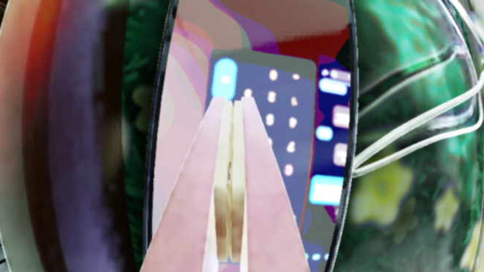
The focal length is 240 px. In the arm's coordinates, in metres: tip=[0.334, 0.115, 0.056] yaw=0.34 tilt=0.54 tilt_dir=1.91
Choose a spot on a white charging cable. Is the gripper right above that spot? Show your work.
White charging cable: at (454, 103)
Going straight down, the gripper lands at: (233, 134)
Gap right in the image ≈ 0.095 m
Gap up in the image ≈ 0.017 m
Image right, in the arm's axes = (cos(yaw), sin(yaw)) = (cos(0.34), sin(0.34)) = (0.943, 0.333)
Image up, in the arm's axes = (-sin(yaw), cos(yaw)) = (-0.333, 0.943)
Move = gap right × image right + gap up × image up = 0.095 × (0.943, 0.333) + 0.017 × (-0.333, 0.943) = (0.084, 0.048) m
Goal = tip + move = (0.334, 0.115) + (0.084, 0.048) = (0.418, 0.163) m
Length of the move = √(0.084² + 0.048²) = 0.097 m
Lined up (within 0.02 m)? 0.097 ≥ 0.02, so no
